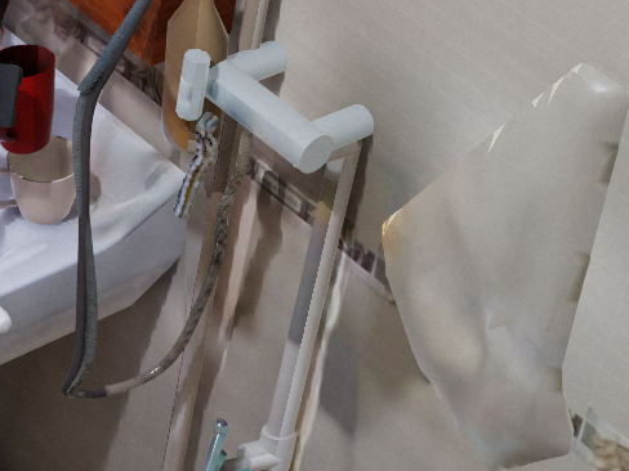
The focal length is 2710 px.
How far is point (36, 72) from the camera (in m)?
3.024
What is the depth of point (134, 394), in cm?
330.4
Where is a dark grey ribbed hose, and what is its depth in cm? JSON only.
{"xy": [117, 41], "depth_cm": 279.4}
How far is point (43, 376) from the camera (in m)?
3.455
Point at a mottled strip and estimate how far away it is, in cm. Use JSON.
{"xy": [196, 171], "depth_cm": 279.6}
